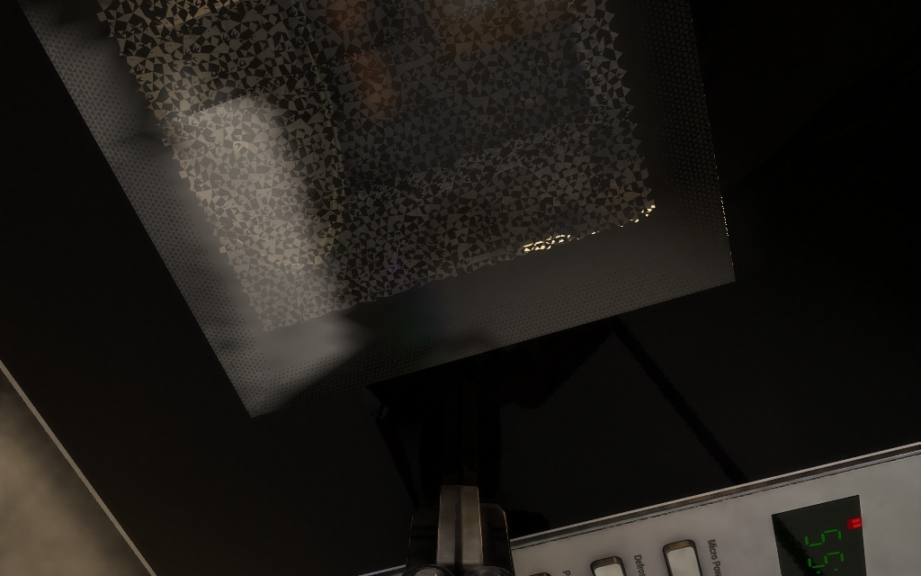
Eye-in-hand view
<question>In the gripper's frame, what is the left/right and up/down move toward the spot at pixel (29, 418)?
Options: right 0.127 m / down 0.023 m | left 0.127 m / up 0.023 m | right 0.127 m / up 0.023 m | left 0.127 m / down 0.023 m</question>
<answer>left 0.127 m / up 0.023 m</answer>
<question>In the wrist-mounted camera's picture, how far above or below the tool's aim does the spot at pixel (581, 553) appear?</question>
<answer>down 0.016 m</answer>
<question>The spot at pixel (567, 549): left or right of the hand?
Options: right | left</question>
<answer>right</answer>
<question>Horizontal alignment with the spot at pixel (581, 553) requires moving which way, left or right?
Options: left | right</question>
<answer>right</answer>
<question>What forward distance along the approach axis separates the fingertips from the spot at pixel (581, 553)?</question>
<answer>0.008 m</answer>
<question>How far must I push the gripper forward so the fingertips line up with the spot at pixel (567, 549)?</question>
<answer>0.008 m</answer>
<question>In the eye-in-hand camera, how far vertically is the spot at pixel (567, 549) from the gripper's approach line?</question>
<answer>down 0.015 m</answer>
